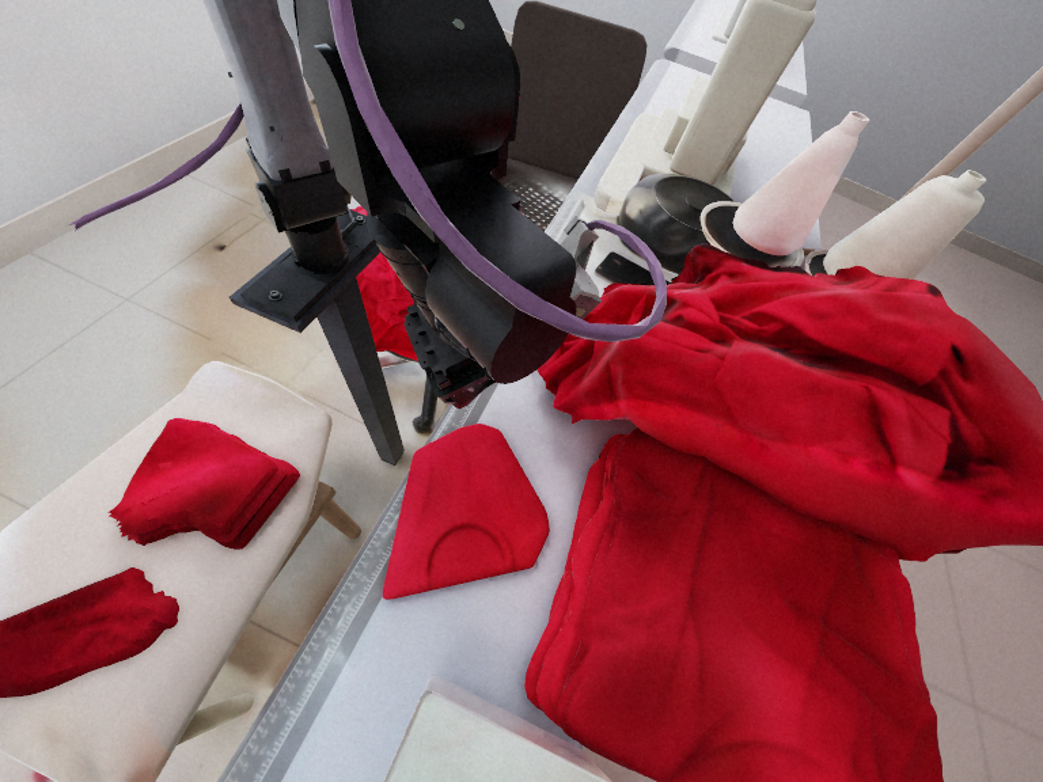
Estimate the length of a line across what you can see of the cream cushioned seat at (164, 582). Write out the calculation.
True size ≈ 36.7 cm
Endpoints: (34, 506), (244, 628)
Size in pixels = √((244 - 34)² + (628 - 506)²) = 243 px
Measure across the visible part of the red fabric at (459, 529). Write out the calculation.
True size ≈ 15.1 cm
Endpoints: (439, 438), (471, 582)
Size in pixels = √((471 - 439)² + (582 - 438)²) = 148 px
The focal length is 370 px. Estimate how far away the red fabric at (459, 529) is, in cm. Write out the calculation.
Depth = focal length · true size / size in pixels = 370 · 15.1 / 148 = 37.8 cm
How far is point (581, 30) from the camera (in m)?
1.064
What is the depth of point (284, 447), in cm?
65.2
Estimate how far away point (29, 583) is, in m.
0.504
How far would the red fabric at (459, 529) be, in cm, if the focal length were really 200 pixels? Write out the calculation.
Depth = focal length · true size / size in pixels = 200 · 15.1 / 148 = 20.4 cm
